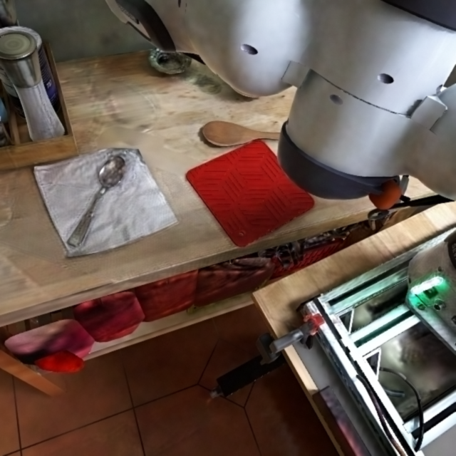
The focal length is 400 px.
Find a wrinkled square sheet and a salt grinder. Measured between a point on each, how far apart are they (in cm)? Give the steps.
Wrinkled square sheet: at (117, 205), depth: about 70.1 cm
Salt grinder: at (44, 118), depth: about 69.5 cm
Gap in the image plane: about 19.7 cm
Depth gap = 70.1 - 69.5 = 0.6 cm
Straight-line distance = sqrt(gap in the image plane^2 + depth gap^2) = sqrt(19.7^2 + 0.6^2) = 19.7 cm
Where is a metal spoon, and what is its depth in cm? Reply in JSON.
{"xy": [109, 179], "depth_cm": 72.3}
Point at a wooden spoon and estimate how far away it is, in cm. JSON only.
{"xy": [234, 135], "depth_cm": 81.6}
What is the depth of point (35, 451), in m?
1.27
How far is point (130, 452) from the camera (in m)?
1.30
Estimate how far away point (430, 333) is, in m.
0.71
